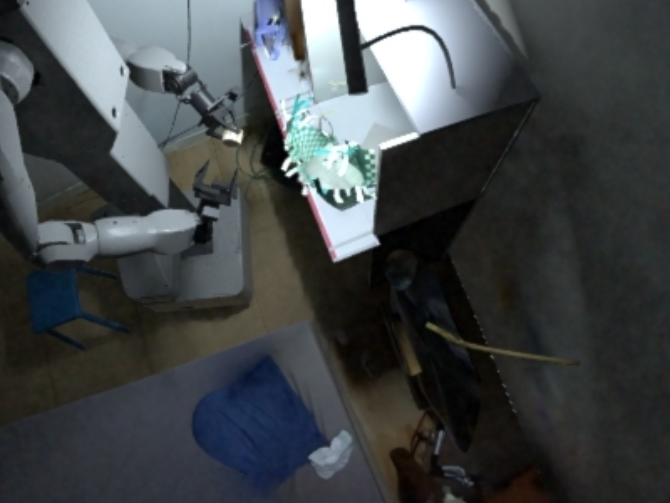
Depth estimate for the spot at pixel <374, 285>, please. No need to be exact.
About 2.1 m.

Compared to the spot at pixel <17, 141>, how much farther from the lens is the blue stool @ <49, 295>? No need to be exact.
About 1.0 m.

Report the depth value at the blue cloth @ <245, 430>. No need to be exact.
About 1.7 m.

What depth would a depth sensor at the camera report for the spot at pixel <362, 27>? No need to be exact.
About 0.9 m.

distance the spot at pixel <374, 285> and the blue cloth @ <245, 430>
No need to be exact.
About 0.8 m.

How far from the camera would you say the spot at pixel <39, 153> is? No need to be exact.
About 1.0 m.

